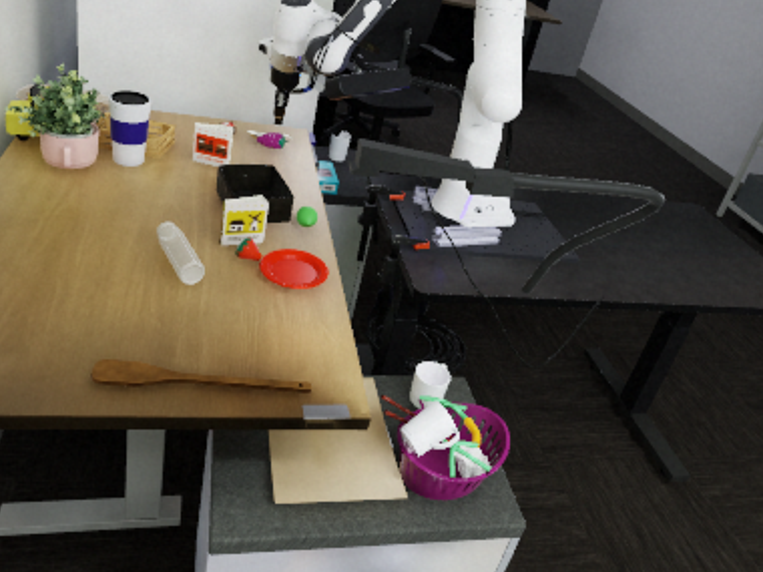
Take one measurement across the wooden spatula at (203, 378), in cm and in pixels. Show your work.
True size ≈ 33.0 cm
Edge pixels: (92, 370), (310, 387)
Size in pixels = √((310 − 92)² + (387 − 370)²) = 219 px
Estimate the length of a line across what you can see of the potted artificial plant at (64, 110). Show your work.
True size ≈ 17.3 cm
Edge pixels: (30, 133), (97, 90)
Size in pixels = √((97 − 30)² + (133 − 90)²) = 80 px
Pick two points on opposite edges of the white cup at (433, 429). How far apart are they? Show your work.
True size ≈ 8.9 cm
Edge pixels: (409, 448), (450, 417)
Size in pixels = √((450 − 409)² + (448 − 417)²) = 51 px
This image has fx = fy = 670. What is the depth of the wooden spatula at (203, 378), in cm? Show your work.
Depth = focal length × true size / size in pixels = 670 × 33.0 / 219 = 101.0 cm
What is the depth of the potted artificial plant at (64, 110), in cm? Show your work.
Depth = focal length × true size / size in pixels = 670 × 17.3 / 80 = 144.9 cm
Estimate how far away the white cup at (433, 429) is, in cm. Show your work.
Depth = focal length × true size / size in pixels = 670 × 8.9 / 51 = 116.9 cm
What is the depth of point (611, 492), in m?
2.061
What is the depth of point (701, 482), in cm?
218.1
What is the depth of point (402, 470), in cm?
120.9
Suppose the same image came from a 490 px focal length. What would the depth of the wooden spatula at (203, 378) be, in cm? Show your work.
Depth = focal length × true size / size in pixels = 490 × 33.0 / 219 = 73.8 cm
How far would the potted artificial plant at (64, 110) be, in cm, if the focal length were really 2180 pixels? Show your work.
Depth = focal length × true size / size in pixels = 2180 × 17.3 / 80 = 471.4 cm
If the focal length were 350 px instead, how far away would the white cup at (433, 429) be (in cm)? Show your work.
Depth = focal length × true size / size in pixels = 350 × 8.9 / 51 = 61.1 cm
